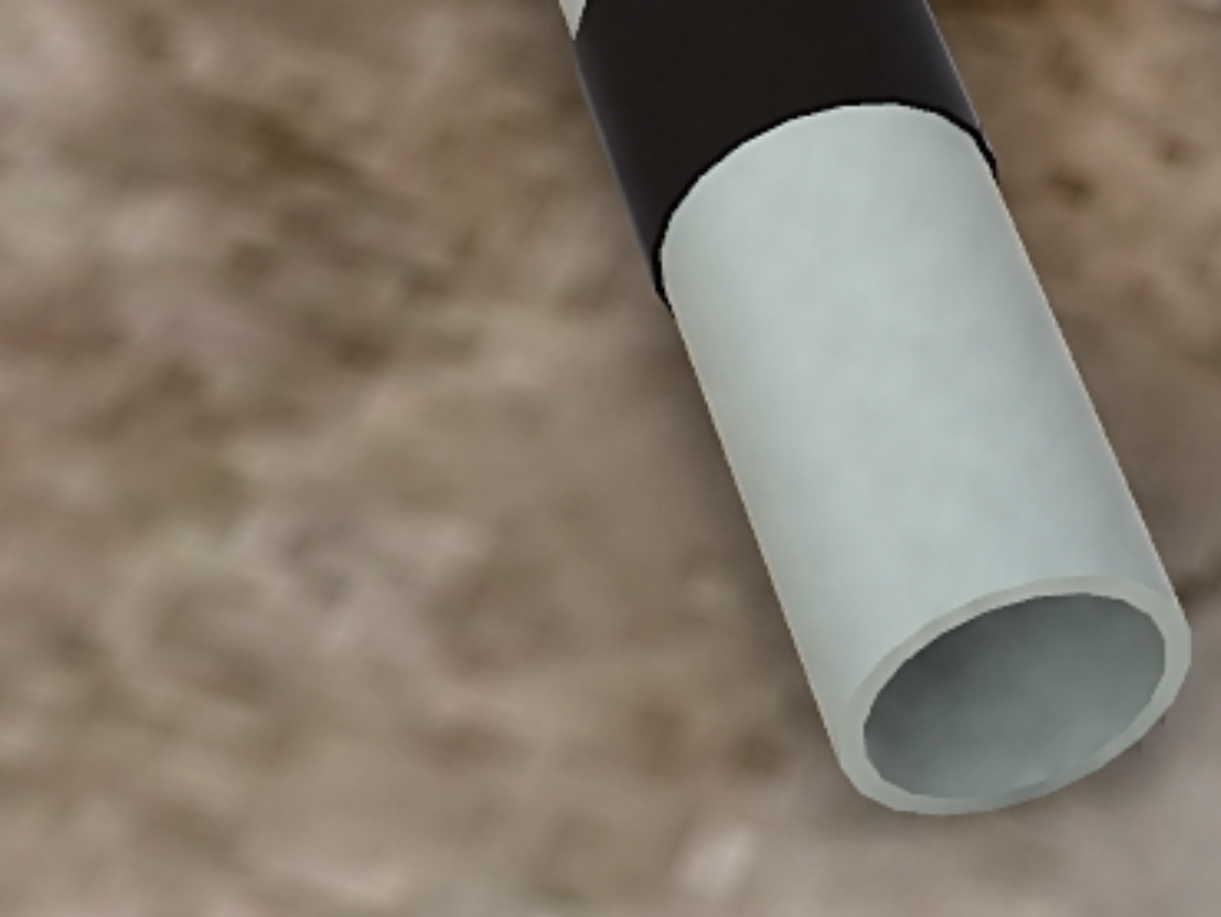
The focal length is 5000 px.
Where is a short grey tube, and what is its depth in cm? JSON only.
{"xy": [878, 432], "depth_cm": 24.0}
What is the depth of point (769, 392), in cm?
24.6
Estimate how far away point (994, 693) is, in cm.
24.9
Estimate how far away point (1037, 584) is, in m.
0.234
